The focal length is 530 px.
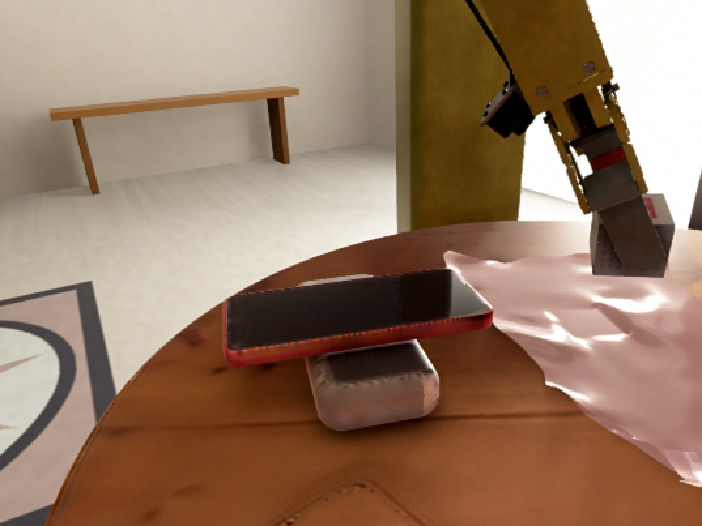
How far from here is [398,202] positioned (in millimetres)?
782

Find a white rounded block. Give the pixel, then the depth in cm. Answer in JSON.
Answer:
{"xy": [413, 388], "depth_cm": 28.9}

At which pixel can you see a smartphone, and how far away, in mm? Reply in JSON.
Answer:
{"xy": [438, 313], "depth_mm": 330}

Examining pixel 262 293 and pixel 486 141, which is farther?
pixel 486 141

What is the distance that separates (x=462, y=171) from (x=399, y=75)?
6.07 inches

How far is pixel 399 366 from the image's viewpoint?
0.299m

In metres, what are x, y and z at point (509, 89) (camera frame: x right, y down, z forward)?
(0.091, -0.099, 0.311)

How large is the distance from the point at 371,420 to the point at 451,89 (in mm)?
445

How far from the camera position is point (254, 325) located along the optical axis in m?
0.327

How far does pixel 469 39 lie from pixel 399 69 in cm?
11.7

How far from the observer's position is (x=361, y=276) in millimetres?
415

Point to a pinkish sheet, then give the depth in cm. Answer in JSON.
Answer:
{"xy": [652, 371], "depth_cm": 32.8}

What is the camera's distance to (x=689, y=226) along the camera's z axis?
2016mm

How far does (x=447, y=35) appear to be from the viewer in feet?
1.951

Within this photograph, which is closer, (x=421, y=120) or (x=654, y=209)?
(x=654, y=209)

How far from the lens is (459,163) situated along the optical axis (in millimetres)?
650

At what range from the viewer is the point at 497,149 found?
2.124ft

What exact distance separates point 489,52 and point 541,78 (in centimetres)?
36.9

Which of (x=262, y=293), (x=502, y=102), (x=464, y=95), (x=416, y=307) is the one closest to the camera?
(x=502, y=102)

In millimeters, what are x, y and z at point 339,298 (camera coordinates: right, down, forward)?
(-8, 24, 356)
